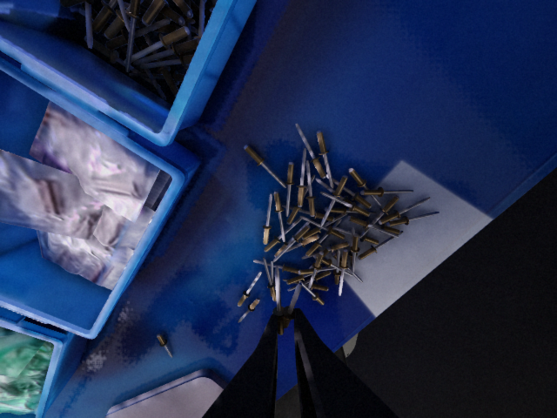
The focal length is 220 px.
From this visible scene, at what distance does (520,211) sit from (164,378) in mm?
1436

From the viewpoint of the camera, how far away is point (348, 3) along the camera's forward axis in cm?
12.1

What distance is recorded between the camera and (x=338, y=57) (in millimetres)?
131

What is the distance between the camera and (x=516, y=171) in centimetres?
15.9

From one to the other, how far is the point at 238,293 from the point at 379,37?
0.715 ft

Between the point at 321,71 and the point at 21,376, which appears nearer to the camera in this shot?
the point at 321,71

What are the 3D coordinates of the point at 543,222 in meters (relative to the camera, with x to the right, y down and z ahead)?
(1.223, 0.062, 1.005)

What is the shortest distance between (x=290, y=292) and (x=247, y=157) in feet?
0.42

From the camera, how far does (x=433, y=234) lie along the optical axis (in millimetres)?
180

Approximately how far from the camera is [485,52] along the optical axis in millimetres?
131

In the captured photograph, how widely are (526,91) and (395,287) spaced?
169mm

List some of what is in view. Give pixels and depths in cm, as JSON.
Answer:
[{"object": "loose rivet", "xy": [290, 171], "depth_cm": 15.3}]

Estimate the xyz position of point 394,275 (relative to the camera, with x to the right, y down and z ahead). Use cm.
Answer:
(10.5, 6.0, 19.7)

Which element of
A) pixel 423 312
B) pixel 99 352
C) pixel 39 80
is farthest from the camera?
pixel 423 312

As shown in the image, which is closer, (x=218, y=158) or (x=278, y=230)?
(x=218, y=158)

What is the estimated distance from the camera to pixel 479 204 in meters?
0.17

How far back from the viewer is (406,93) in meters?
0.14

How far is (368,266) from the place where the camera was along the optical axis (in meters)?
0.19
